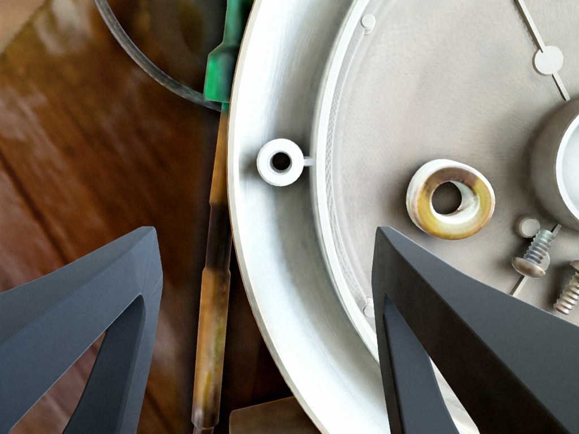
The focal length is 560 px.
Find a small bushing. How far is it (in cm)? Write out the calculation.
Position in the image: (479, 207)
Opposite edges: (408, 186), (491, 214)
Size in pixels = sqrt((491 - 408)**2 + (214 - 186)**2) = 88 px
Actual size ~ 2.2 cm
Distance = focal length * actual size / size in pixels = 560 * 2.2 / 88 = 14.0 cm
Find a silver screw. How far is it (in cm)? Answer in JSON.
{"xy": [532, 270], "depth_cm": 14.7}
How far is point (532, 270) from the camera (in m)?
0.147
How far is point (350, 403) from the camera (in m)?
0.143
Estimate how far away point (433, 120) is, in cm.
15.1
